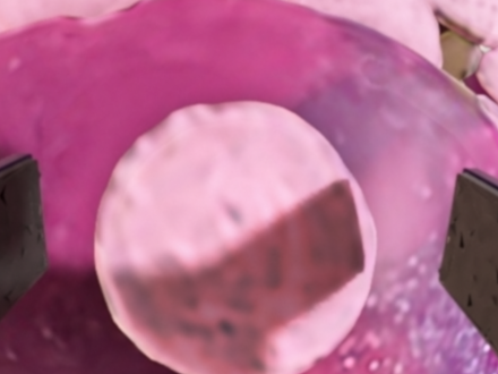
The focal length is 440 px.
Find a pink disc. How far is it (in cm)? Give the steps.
Position in the image: (280, 244)
Edges: (133, 144), (335, 347)
Apparent size = √((335 − 133)² + (347 − 144)²) = 286 px
Physical size ≈ 8.2 cm
Depth = focal length × physical size / apparent size = 440 × 8.2 / 286 = 12.6 cm
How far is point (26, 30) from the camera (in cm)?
13.4
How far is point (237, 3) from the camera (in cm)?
13.5
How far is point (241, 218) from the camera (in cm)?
12.0
